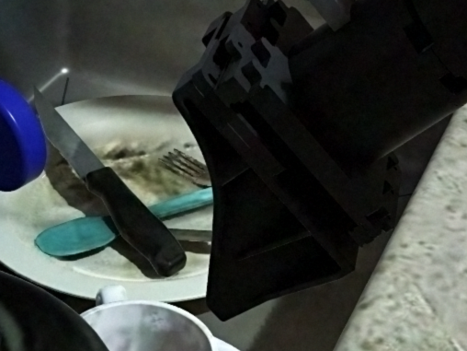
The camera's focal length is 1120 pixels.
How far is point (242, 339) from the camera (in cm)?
79.2
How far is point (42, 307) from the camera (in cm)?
28.2
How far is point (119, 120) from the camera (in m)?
0.959
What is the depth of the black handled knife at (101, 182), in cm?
86.7
